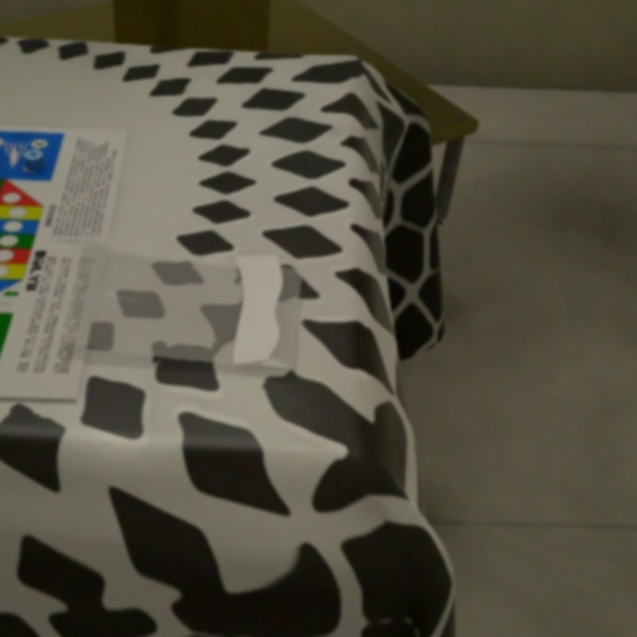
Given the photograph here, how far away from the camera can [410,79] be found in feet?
3.92

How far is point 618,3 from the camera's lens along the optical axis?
170.6 centimetres

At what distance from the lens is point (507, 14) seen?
170.6 cm

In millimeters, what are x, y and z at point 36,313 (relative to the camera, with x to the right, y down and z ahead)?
(-140, -3, 458)

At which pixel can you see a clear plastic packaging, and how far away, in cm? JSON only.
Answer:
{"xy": [126, 297], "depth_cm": 46.7}

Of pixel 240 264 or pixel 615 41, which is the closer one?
pixel 240 264

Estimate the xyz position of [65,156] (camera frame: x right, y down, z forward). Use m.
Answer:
(-0.154, -0.099, 0.567)

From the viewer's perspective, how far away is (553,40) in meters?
1.74

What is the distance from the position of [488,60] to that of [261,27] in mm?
791

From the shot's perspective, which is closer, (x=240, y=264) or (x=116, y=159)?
(x=240, y=264)

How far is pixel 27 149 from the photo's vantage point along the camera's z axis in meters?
0.57

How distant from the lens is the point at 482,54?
175.2cm

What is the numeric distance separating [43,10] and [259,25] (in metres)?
0.74

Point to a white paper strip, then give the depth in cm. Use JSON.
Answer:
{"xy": [256, 336], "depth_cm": 44.5}

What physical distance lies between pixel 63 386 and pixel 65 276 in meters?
0.08

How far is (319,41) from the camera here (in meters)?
1.25

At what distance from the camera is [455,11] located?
169.6 centimetres

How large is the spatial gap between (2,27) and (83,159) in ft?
2.50
